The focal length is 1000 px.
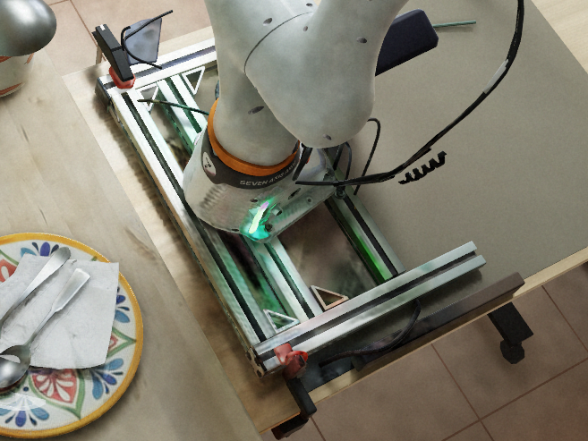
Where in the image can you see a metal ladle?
[20, 35]

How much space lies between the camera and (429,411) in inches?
91.54

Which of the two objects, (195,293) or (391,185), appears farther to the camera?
(391,185)

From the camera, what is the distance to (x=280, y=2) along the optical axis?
1074 mm

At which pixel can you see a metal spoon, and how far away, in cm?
(1,366), 118.3 cm

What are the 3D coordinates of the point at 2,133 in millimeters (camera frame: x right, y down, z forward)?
(-398, -119, 1341)

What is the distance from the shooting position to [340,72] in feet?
3.430

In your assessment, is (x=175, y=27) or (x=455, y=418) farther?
(x=175, y=27)

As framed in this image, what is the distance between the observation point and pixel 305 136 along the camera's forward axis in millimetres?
1071

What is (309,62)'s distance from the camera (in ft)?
3.427

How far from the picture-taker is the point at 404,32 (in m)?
1.273

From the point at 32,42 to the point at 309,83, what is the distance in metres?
0.310

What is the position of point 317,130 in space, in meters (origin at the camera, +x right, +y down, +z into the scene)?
(0.025, -0.096, 1.060)

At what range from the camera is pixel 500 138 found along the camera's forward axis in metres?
1.622

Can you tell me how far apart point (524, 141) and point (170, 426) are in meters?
0.767

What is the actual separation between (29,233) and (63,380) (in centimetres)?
19.9

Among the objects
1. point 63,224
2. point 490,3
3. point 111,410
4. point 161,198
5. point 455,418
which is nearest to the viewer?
point 111,410

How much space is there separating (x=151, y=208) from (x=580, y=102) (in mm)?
759

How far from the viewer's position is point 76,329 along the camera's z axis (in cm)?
122.8
